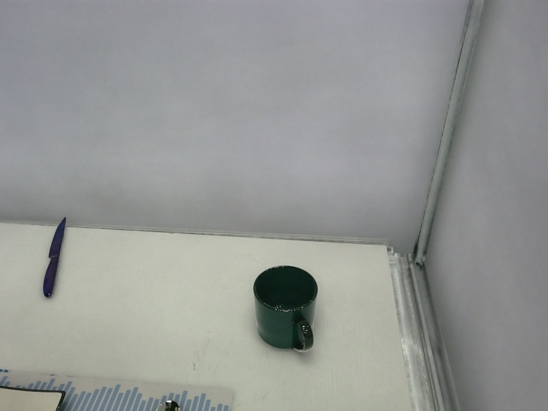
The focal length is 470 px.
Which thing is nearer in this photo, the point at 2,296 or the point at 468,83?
the point at 468,83

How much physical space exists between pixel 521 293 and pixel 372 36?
42.2 cm

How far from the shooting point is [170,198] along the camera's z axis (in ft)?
3.00

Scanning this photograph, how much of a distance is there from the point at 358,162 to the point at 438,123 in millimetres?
144

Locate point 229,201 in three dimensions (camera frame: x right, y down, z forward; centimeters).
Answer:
(-8.5, -0.8, 90.7)

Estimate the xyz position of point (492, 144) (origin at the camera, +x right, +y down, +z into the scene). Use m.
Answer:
(0.271, -0.075, 0.589)

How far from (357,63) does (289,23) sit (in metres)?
0.12

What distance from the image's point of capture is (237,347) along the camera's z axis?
2.224 ft

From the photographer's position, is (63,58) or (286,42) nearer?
(286,42)

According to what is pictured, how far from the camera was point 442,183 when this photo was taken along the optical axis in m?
0.81

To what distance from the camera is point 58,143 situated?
0.87m

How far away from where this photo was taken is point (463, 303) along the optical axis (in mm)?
667

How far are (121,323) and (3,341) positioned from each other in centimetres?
16.7

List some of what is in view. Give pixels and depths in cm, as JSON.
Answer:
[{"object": "knife", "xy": [47, 281], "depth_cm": 77.6}, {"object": "dark green mug", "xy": [275, 286], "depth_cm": 70.7}]

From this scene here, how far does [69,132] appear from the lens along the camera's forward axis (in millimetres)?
855

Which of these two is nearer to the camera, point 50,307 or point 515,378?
point 515,378

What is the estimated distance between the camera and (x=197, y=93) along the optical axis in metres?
0.79

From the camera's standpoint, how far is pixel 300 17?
70.4 cm
